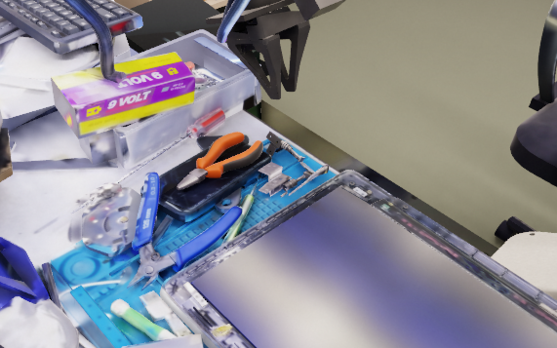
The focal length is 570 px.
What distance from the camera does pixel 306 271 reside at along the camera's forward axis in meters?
0.536

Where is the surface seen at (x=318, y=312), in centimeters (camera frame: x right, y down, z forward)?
(3.5, 12.2, 50.1)

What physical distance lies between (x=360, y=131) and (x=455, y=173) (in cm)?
35.5

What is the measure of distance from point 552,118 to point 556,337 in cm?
80.6

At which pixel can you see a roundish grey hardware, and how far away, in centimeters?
(117, 216), 57.5 centimeters

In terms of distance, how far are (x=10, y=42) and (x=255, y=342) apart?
55.4cm

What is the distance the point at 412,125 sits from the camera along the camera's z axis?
6.772 feet

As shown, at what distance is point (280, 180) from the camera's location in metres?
0.632

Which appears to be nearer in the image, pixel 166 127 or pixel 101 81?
pixel 101 81

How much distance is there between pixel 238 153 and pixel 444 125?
1569 mm

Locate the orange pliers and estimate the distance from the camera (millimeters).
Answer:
(231, 163), 618 millimeters

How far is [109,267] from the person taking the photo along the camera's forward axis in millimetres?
538

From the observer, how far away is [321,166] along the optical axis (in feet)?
2.198

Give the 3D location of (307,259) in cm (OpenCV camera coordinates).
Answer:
(2.8, 8.2, 54.7)

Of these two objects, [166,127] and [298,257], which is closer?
[298,257]

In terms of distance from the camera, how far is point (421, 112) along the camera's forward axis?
6.984 feet

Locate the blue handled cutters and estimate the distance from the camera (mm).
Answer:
[187,252], 540 mm

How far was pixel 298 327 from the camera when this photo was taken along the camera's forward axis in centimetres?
48.9

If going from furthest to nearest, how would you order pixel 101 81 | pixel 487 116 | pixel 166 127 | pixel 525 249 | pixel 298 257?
pixel 487 116 > pixel 525 249 > pixel 166 127 > pixel 101 81 > pixel 298 257

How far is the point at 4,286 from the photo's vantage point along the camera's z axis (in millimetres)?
443
